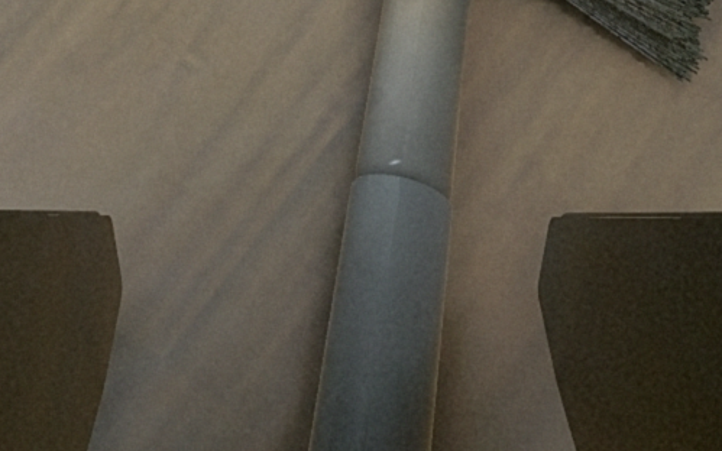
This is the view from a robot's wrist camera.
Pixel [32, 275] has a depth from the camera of 9 centimeters.
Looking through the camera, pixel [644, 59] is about 19 centimeters away.
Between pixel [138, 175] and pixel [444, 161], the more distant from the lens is pixel [138, 175].
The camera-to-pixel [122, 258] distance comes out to 18 centimeters.
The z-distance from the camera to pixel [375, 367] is 14 centimeters.
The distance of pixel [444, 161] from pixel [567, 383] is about 5 centimeters.
